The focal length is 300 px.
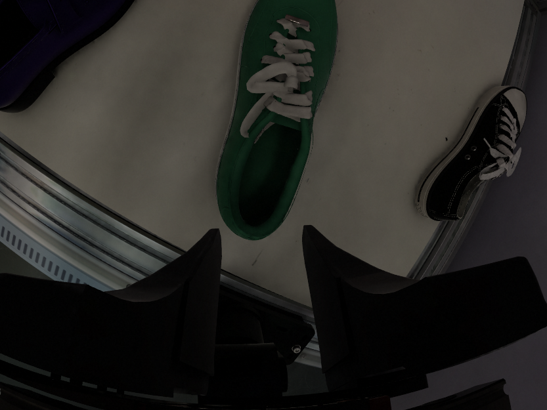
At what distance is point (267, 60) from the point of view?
22.1cm

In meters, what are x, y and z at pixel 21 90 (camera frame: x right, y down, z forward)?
(-0.274, -0.113, 0.230)

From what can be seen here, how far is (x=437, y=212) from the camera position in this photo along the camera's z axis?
1.063 feet

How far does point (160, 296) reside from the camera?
0.224 ft

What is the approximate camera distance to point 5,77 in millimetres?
192

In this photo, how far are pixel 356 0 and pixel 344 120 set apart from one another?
0.498ft

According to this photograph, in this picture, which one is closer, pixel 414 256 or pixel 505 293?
pixel 505 293

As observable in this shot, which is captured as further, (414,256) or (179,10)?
(414,256)

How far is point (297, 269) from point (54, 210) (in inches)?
12.27

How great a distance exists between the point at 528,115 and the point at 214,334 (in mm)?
597

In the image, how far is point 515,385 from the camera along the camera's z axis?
0.252 meters

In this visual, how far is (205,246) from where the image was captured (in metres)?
0.119

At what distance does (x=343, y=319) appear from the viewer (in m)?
0.077

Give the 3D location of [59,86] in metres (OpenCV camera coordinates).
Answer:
(-0.249, -0.129, 0.268)

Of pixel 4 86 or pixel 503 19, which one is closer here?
pixel 4 86

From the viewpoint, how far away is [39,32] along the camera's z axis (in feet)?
0.617

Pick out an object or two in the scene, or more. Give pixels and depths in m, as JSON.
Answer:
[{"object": "black shoe", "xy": [432, 202], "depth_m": 0.333}, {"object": "green shoe", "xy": [255, 86], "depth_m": 0.209}]

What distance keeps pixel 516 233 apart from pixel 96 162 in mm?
582
